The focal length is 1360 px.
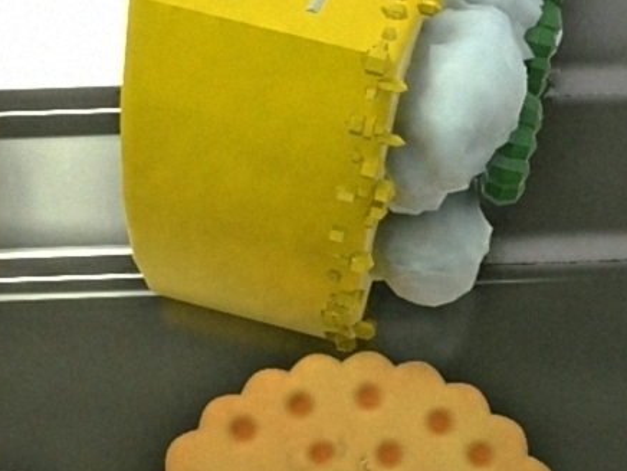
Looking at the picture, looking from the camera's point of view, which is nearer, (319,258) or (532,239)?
(319,258)

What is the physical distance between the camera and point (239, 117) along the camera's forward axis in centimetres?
13.0

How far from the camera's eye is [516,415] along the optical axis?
15.9 cm

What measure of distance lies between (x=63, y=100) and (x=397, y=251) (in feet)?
0.172

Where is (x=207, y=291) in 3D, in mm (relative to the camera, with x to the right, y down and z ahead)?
(-12, 6, 156)

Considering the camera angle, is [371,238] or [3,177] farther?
[3,177]

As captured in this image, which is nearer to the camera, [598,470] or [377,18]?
[377,18]

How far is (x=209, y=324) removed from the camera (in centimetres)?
16.3

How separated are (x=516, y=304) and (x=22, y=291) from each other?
59 mm

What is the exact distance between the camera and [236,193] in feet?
0.448

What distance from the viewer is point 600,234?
0.166 metres

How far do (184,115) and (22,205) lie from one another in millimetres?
45

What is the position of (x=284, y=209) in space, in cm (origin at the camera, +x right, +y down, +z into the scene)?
(-0.3, -0.3, 13.6)

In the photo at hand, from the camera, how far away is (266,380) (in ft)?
0.489

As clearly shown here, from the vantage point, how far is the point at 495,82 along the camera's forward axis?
0.430ft

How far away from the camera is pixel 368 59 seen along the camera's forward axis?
0.401ft

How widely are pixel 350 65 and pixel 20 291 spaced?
6.0cm

